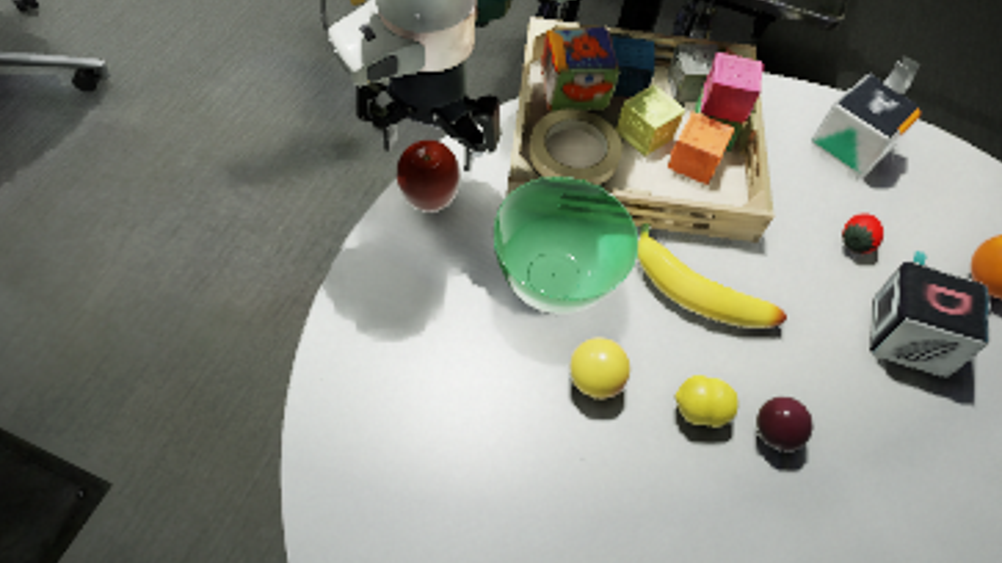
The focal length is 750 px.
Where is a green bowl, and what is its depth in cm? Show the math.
Position in the image: (586, 227)
Endpoints: (494, 245), (637, 245)
Apparent size = 637 - 494 = 143 px
Real size ≈ 14.9 cm
Depth = focal length * real size / apparent size = 750 * 14.9 / 143 = 78.1 cm
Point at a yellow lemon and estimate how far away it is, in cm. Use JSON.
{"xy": [719, 401], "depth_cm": 71.2}
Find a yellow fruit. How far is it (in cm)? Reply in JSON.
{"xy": [600, 379], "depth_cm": 71.7}
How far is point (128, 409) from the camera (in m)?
1.48
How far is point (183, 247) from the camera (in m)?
1.70
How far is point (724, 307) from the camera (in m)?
0.78
